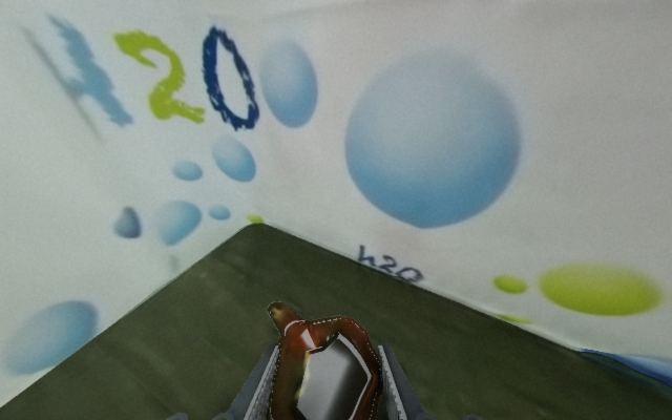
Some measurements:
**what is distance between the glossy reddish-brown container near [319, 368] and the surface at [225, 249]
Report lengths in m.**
0.216m

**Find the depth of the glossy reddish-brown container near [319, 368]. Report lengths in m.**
0.145m

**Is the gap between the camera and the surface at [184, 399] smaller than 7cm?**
no

